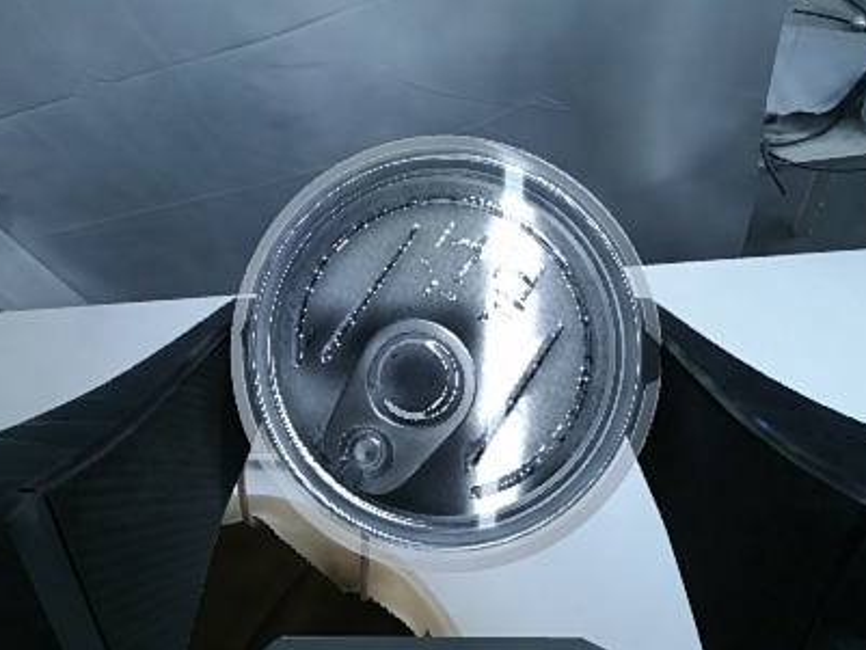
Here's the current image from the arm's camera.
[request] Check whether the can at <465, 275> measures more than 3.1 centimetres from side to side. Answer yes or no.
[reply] yes
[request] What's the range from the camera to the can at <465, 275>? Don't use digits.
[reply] ten centimetres
